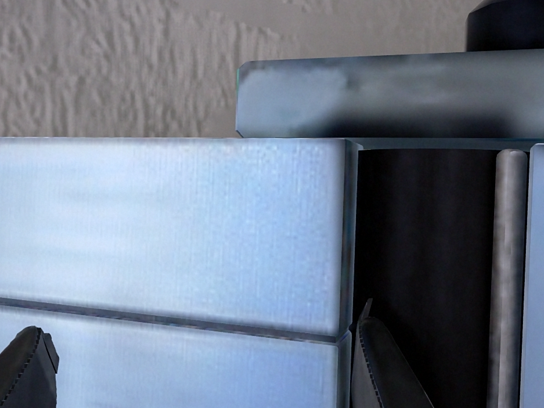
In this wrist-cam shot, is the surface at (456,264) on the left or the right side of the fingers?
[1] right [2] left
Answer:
[1]
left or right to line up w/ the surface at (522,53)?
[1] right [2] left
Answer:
[1]
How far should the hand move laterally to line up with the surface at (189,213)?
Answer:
Left 4 mm.
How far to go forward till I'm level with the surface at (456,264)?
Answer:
6 mm.
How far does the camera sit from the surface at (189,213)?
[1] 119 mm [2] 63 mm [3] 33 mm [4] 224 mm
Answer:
[1]
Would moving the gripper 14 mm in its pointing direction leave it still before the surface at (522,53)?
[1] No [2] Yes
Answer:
[2]
